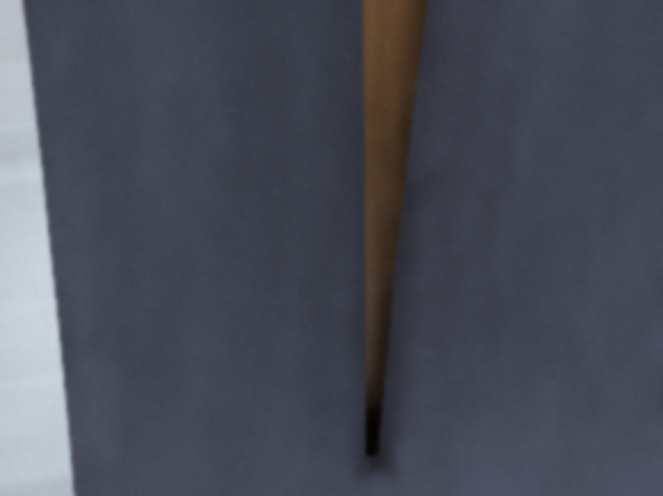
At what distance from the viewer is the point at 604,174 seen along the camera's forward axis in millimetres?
105

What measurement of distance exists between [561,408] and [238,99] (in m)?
0.04

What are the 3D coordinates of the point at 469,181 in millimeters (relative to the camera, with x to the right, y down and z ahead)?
(10, -5, 104)

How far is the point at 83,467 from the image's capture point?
0.11 meters

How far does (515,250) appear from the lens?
10.6cm

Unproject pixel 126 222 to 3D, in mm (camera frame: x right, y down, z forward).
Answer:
(-14, -2, 100)

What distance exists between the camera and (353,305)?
107 millimetres

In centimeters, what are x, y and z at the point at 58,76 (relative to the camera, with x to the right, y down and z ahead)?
(-1.8, -1.1, 9.6)

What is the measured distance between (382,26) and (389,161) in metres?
0.01

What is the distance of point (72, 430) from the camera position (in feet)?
0.35

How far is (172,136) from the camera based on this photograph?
0.322ft

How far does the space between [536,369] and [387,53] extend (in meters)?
0.03

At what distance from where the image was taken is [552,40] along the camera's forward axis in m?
0.10

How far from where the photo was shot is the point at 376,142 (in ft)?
0.35

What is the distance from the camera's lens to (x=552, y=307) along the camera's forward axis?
10.8cm

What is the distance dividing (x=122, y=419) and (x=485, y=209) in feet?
0.10

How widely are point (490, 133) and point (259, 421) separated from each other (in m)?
0.03
